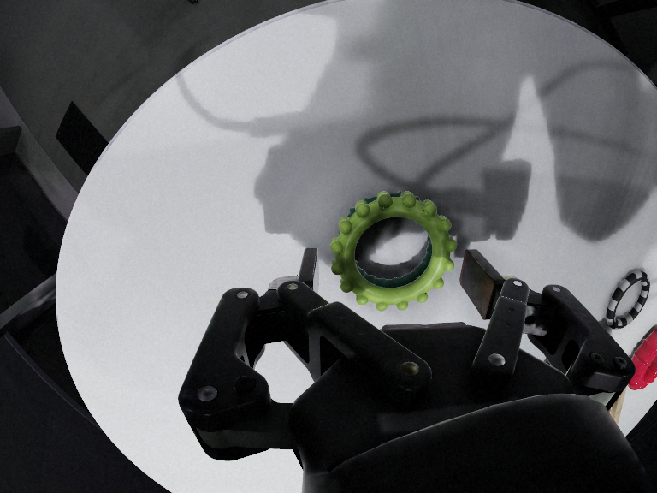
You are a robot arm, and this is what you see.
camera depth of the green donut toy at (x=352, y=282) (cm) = 16.3
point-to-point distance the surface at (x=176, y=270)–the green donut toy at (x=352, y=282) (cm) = 11.9
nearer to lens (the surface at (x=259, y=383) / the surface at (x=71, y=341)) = surface at (x=259, y=383)
